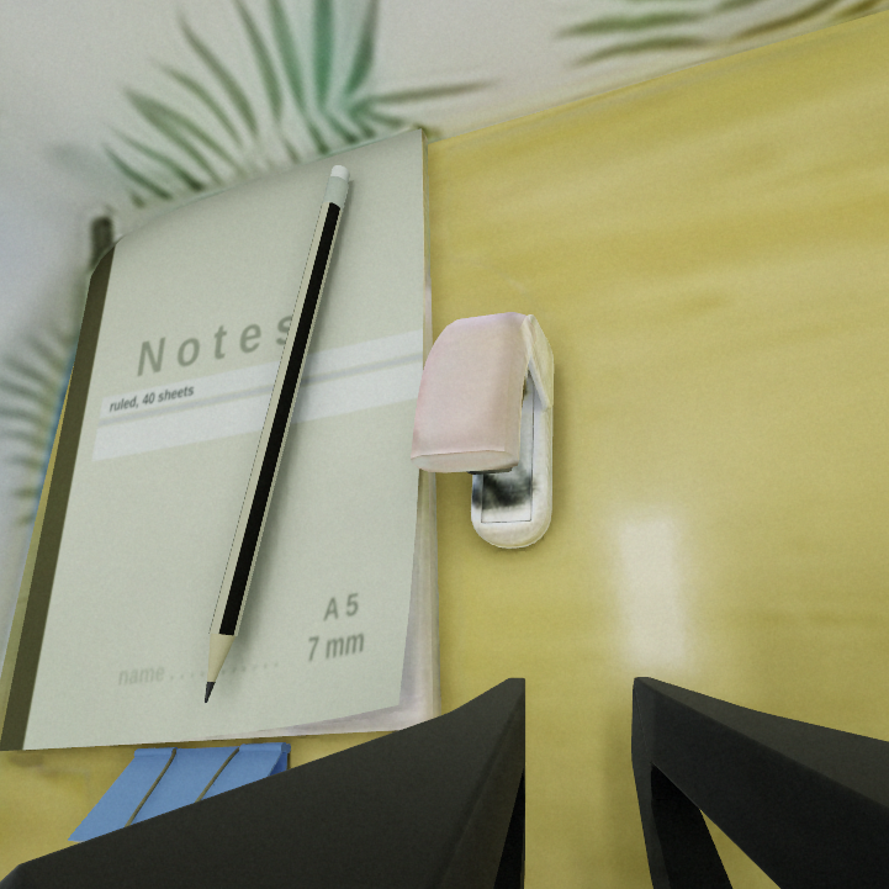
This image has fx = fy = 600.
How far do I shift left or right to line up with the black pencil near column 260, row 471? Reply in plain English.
I'd say 9.1 centimetres left.

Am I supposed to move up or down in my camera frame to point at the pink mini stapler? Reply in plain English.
I'd say up.

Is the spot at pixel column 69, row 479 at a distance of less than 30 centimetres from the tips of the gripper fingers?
Yes

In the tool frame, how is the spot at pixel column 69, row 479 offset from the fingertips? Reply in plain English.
The fingertips will meet the spot at pixel column 69, row 479 after a gripper-frame move of 18.1 centimetres left, 1.7 centimetres up and 13.3 centimetres forward.

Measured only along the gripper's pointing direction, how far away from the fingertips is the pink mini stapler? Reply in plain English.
4.9 centimetres or so.

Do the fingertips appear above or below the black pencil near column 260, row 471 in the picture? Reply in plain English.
The fingertips appear below the black pencil near column 260, row 471 in the picture.

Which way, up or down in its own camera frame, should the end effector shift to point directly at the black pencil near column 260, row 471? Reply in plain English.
Up, toward the black pencil near column 260, row 471.

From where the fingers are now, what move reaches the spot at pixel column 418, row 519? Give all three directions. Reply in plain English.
I'd say 4.1 centimetres left, 1.2 centimetres up and 8.6 centimetres forward.

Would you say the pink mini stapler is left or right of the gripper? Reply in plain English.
Left!

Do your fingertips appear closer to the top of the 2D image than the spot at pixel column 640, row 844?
Yes.

